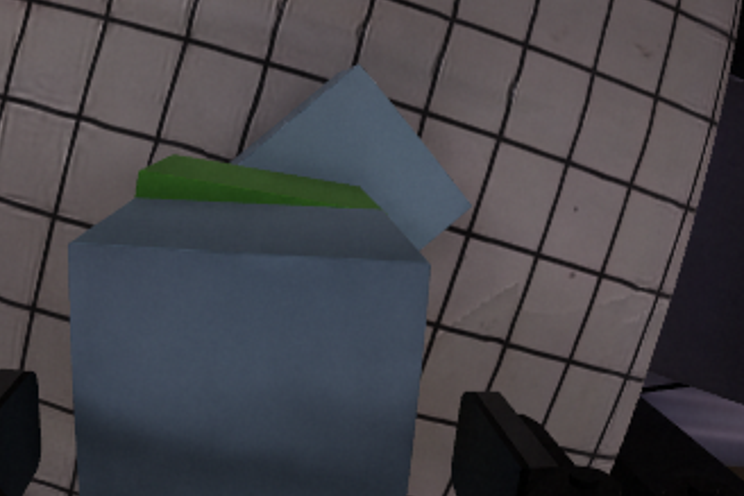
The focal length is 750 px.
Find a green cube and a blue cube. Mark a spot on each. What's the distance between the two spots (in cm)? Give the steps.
Green cube: at (153, 180), depth ≈ 20.6 cm
Blue cube: at (198, 354), depth ≈ 14.3 cm
Gap in the image plane ≈ 4.2 cm
Depth gap = 20.6 − 14.3 = 6.3 cm
Straight-line distance = √(gap in the image plane² + depth gap²) = √(4.2² + 6.3²) = 7.6 cm
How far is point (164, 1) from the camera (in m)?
0.33
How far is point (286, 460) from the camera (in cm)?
14.7
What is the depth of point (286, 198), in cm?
20.7
